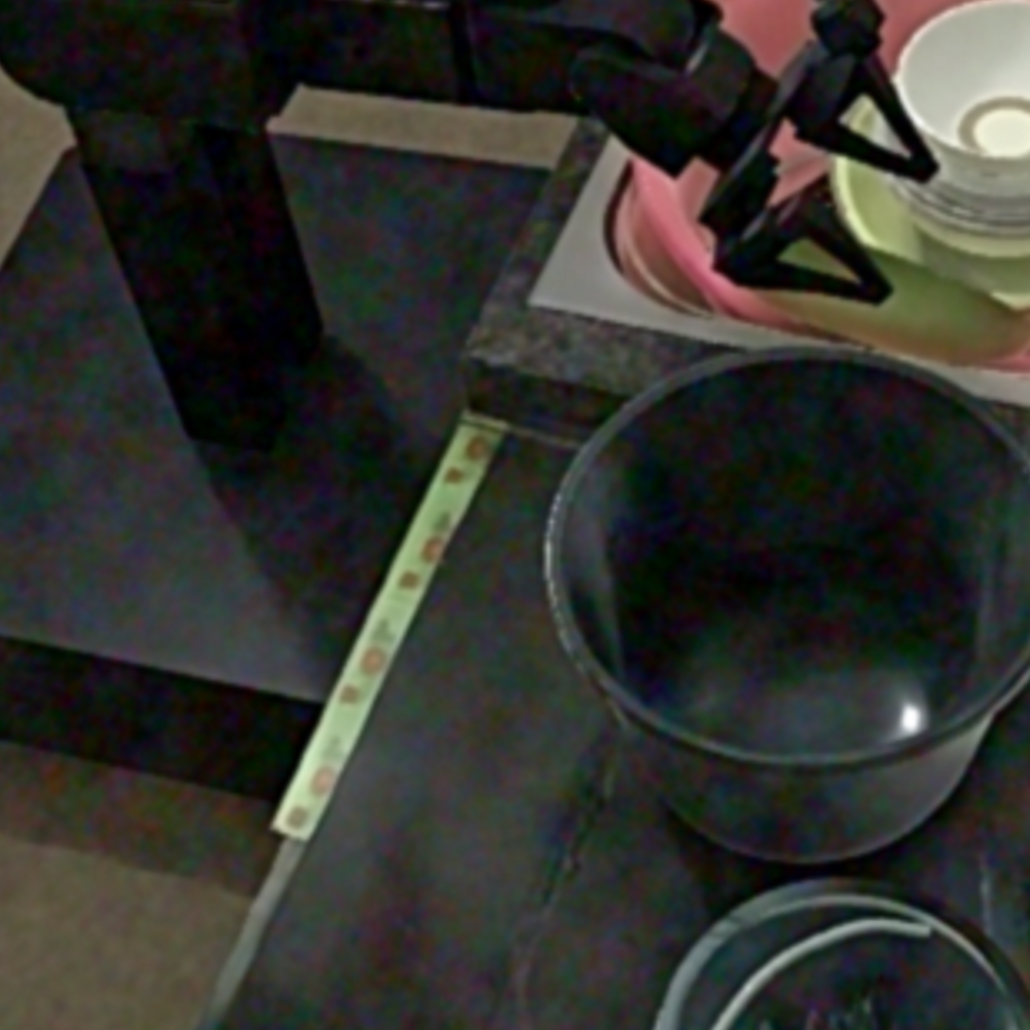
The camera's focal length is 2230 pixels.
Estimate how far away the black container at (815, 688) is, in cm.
105.0
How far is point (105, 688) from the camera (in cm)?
190.7
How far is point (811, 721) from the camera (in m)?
1.144
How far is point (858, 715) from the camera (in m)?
1.142
